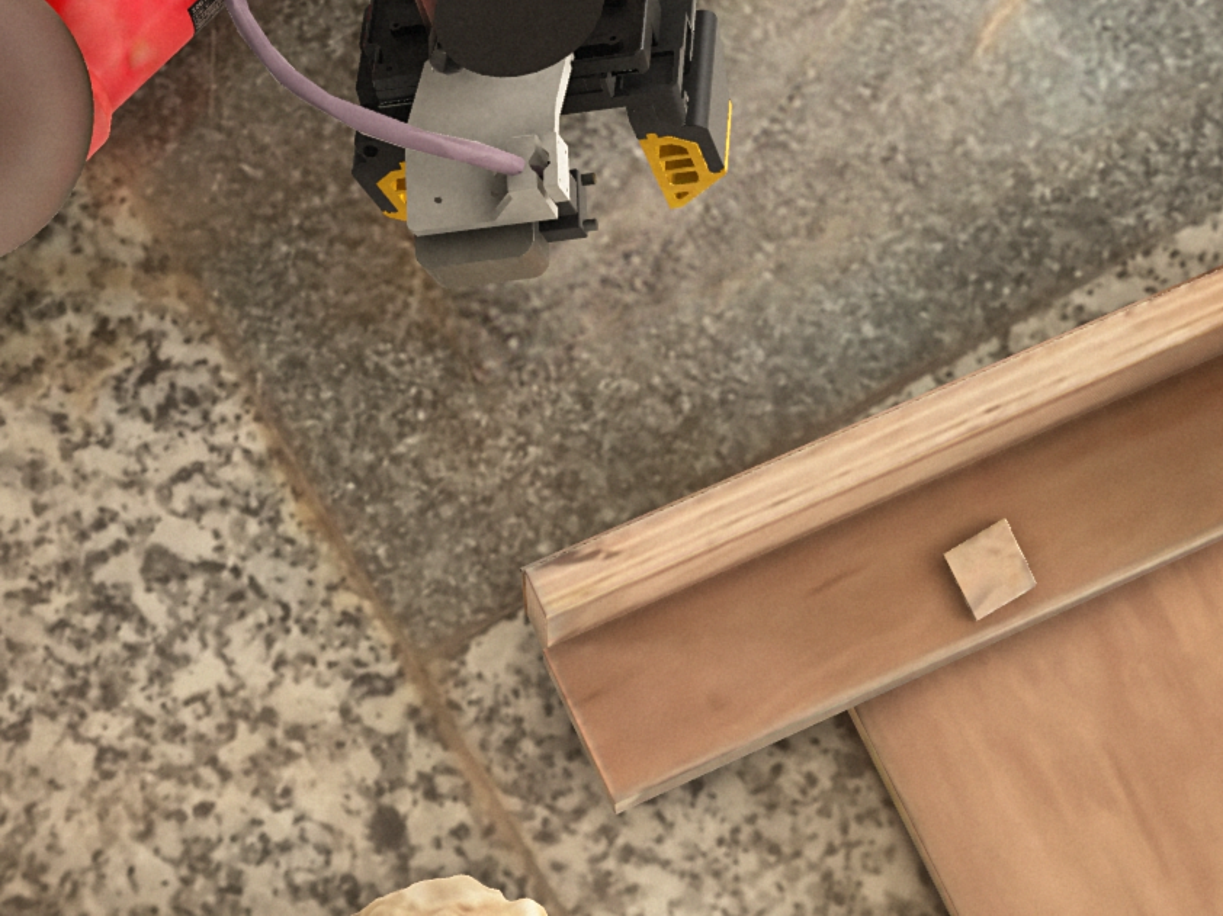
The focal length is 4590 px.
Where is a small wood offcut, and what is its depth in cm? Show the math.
Location: (982, 571)
Endpoints: (973, 536), (1006, 602)
Size in the image = sqrt((1006 - 973)^2 + (602 - 536)^2) = 74 px
True size: about 2.9 cm
Distance = focal length * true size / size in the image = 4590 * 2.9 / 74 = 179.9 cm
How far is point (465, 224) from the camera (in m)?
1.544
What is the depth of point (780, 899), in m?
1.767
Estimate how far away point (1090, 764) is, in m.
1.762
